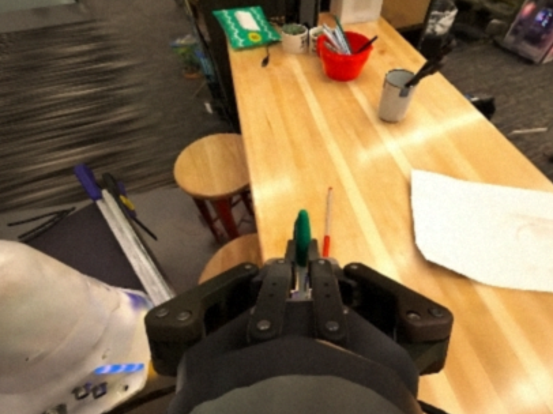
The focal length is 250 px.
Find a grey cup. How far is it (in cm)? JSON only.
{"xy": [390, 101], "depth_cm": 56.4}
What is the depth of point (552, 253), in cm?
42.3
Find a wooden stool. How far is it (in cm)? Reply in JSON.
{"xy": [218, 172], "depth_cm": 94.1}
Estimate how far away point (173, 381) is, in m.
0.355
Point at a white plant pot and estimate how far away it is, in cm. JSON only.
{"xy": [296, 36], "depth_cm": 75.4}
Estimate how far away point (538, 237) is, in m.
0.440
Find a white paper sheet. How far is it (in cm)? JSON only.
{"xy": [514, 234], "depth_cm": 44.2}
